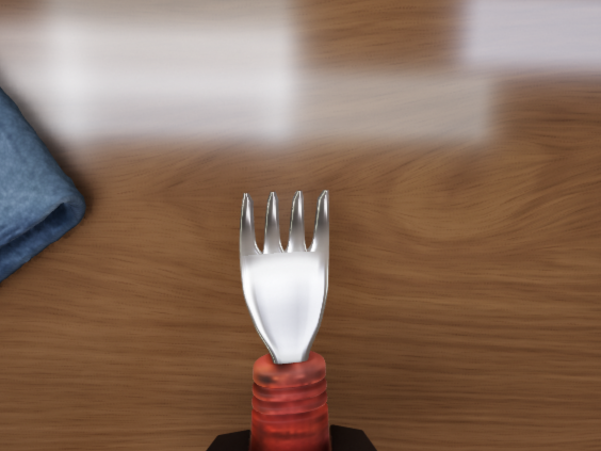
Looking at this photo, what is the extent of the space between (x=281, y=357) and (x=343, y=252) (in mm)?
62

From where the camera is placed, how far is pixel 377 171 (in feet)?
0.650

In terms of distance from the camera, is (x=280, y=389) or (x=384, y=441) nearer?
(x=280, y=389)

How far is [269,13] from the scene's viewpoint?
0.185 metres

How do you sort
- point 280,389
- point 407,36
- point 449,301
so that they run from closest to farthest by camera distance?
point 280,389 → point 407,36 → point 449,301

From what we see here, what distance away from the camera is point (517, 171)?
0.199 metres

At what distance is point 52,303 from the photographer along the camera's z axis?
20.5 centimetres

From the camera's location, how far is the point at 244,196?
14.5cm

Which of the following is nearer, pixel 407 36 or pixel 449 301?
pixel 407 36

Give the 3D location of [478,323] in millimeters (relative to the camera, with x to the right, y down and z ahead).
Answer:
(69, 38, 212)

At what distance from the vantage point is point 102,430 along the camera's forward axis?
0.714 ft

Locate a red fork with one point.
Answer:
(297, 277)

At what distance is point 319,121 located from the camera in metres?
0.194

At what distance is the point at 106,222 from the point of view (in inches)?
7.85

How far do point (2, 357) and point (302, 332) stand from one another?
12.8 cm

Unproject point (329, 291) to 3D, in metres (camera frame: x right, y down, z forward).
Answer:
(0.011, 0.025, 0.208)

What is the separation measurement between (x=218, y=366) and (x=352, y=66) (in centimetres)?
12.1

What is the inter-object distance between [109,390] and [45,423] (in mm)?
30
